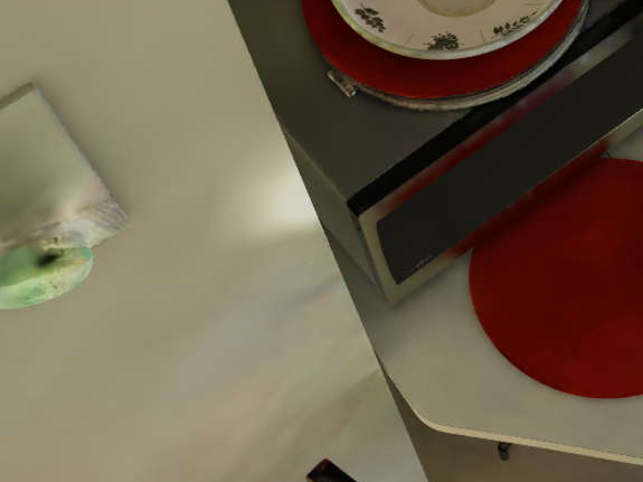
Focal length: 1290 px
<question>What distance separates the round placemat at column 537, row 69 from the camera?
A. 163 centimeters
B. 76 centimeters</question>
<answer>A</answer>
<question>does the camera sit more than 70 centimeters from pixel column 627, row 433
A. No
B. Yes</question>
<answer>B</answer>
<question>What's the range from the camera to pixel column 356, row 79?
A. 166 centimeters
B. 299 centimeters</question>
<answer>A</answer>
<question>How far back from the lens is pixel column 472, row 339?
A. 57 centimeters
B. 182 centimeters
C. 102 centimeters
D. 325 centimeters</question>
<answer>B</answer>
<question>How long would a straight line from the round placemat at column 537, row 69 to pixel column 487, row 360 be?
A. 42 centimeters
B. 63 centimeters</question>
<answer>A</answer>
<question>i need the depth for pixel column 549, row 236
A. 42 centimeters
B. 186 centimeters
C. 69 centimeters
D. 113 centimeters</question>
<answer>B</answer>
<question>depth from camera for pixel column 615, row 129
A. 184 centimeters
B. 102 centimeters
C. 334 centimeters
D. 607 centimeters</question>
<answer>A</answer>
